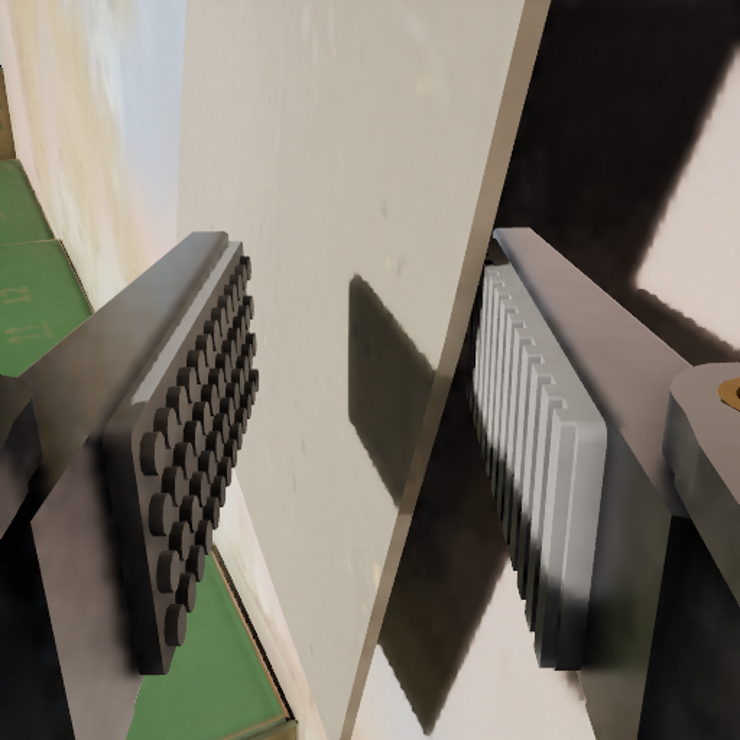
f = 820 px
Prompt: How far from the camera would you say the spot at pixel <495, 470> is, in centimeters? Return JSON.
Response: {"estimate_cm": 8.6}

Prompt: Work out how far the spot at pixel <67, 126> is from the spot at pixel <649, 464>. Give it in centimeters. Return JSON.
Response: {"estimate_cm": 51.5}

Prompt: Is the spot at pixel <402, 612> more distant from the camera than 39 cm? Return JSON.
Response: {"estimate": false}

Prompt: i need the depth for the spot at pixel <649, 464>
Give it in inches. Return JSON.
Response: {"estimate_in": 1.9}

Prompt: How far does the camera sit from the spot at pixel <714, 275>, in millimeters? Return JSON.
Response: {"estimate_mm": 97}

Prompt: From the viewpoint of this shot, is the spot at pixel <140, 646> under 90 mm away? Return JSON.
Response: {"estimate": true}

